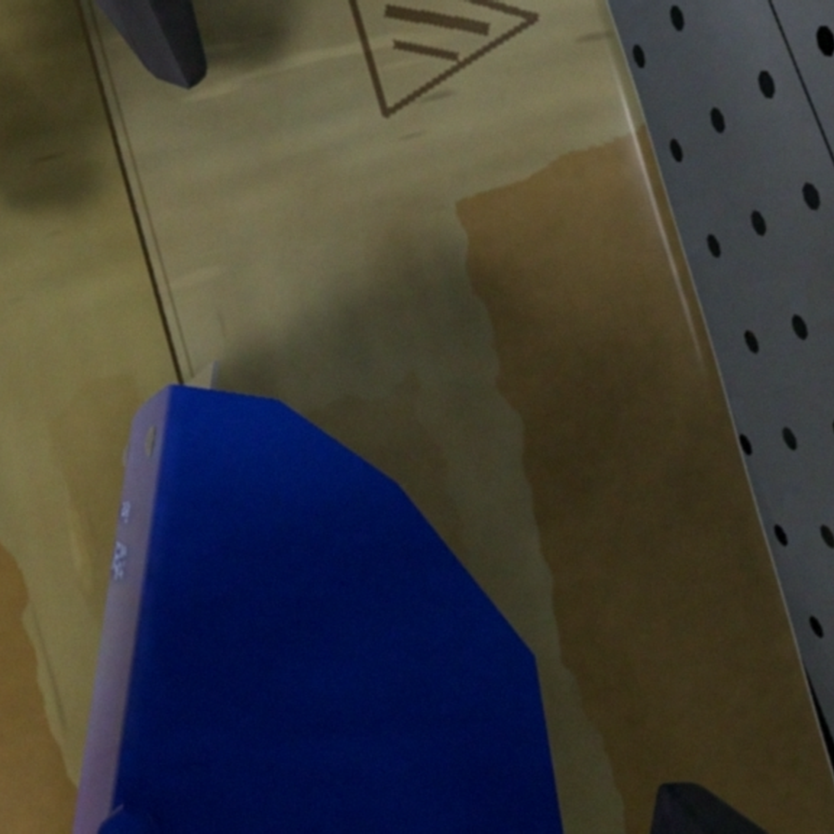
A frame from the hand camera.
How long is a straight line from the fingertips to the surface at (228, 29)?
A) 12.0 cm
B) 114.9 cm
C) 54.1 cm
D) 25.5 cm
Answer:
A
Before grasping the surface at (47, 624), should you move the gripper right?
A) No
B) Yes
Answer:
A
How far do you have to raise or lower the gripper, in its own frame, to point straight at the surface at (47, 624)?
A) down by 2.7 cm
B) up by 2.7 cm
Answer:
A
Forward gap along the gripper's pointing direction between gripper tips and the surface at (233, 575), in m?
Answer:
0.020 m
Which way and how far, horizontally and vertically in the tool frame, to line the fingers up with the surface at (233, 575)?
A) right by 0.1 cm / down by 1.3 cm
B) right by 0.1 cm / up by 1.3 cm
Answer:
B
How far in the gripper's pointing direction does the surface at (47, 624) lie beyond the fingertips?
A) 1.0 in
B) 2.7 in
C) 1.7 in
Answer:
B
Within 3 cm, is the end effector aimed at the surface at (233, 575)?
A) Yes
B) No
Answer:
A
